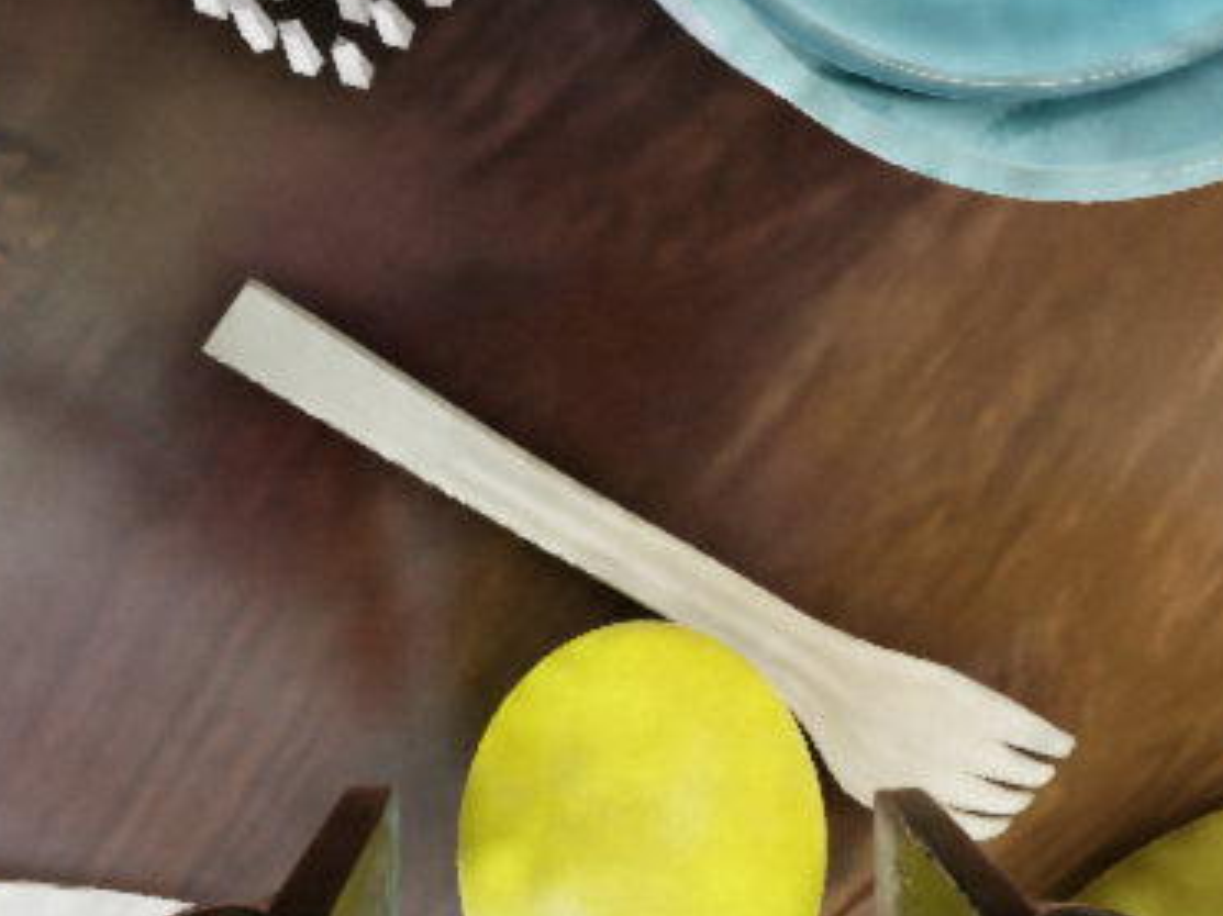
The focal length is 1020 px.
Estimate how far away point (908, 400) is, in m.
0.147
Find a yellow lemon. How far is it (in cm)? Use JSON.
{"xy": [697, 779], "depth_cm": 11.2}
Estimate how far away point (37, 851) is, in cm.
14.2
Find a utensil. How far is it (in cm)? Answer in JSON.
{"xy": [865, 693], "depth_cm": 14.8}
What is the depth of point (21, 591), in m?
0.130
